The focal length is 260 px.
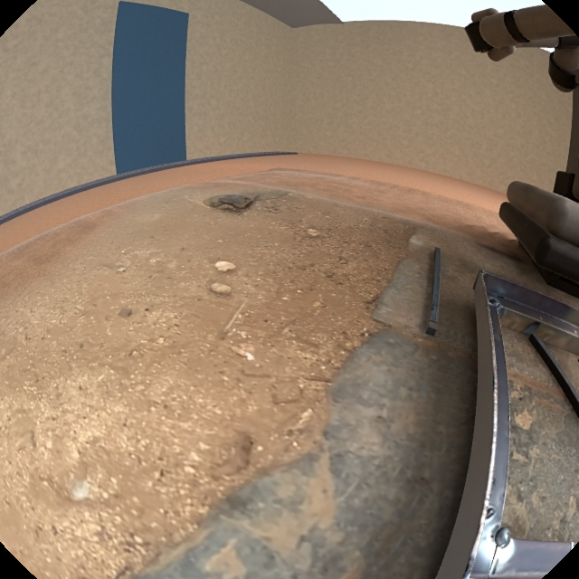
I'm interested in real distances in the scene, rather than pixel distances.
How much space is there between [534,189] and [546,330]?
429 millimetres

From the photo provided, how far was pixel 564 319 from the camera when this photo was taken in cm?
24.1

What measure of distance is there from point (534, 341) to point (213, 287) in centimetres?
45.1

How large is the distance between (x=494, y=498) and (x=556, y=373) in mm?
225

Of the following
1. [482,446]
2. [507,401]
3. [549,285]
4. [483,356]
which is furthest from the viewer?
[549,285]

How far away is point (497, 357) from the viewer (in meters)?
0.20

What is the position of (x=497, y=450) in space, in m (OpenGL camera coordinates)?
(0.149, -0.115, -0.123)

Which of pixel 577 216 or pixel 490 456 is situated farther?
pixel 577 216

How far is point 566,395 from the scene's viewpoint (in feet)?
0.55

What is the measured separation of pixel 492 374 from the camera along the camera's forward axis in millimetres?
156

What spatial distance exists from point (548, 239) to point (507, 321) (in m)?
0.25

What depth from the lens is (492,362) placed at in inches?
6.55

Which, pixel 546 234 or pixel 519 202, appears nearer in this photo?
pixel 546 234

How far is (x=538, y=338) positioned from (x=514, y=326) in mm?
44

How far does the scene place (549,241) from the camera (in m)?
0.33

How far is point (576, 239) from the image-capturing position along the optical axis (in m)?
0.29

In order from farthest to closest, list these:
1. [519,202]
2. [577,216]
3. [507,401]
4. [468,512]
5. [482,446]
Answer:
[519,202], [577,216], [507,401], [482,446], [468,512]

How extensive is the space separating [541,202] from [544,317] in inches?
11.94

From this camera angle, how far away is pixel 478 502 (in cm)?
8.4

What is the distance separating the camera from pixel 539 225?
392 mm

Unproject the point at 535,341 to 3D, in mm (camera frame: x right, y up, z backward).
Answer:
(333, -71, -244)

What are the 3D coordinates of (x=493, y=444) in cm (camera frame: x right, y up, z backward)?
(12.4, -9.4, -10.7)

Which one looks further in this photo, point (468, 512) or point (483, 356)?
point (483, 356)
